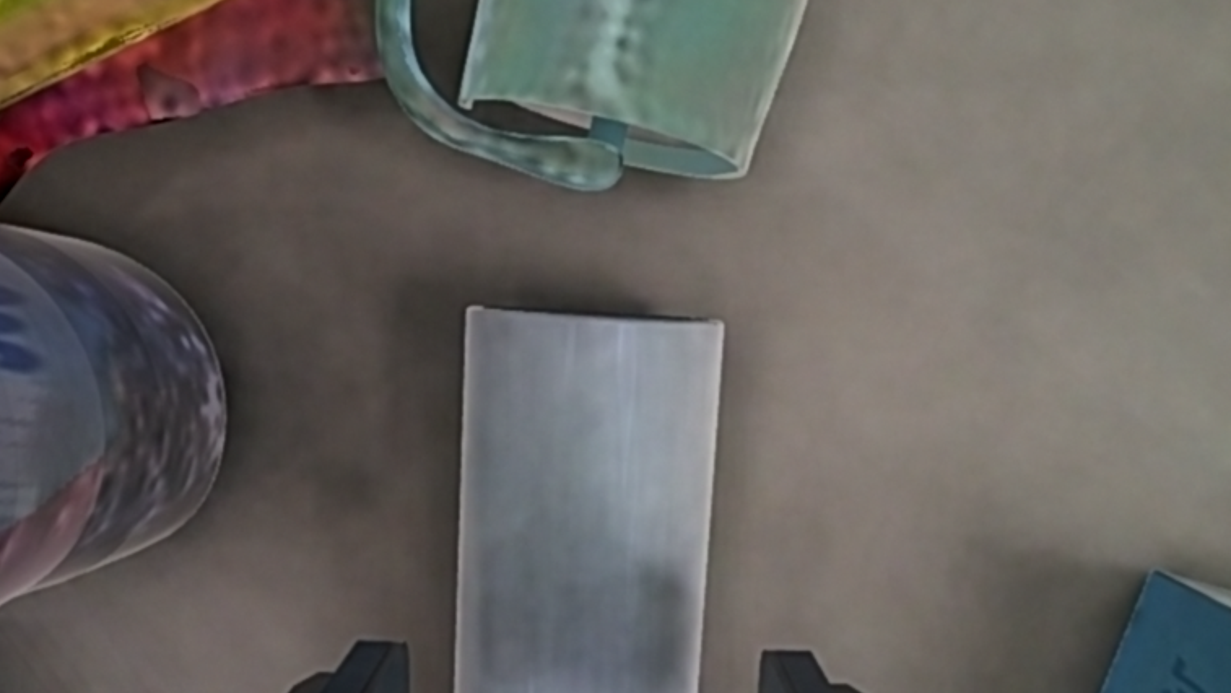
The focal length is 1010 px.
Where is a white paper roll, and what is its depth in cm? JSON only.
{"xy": [558, 464], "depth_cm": 15.6}
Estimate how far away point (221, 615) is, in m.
0.20
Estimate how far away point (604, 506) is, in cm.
15.7
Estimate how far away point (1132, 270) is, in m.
0.19
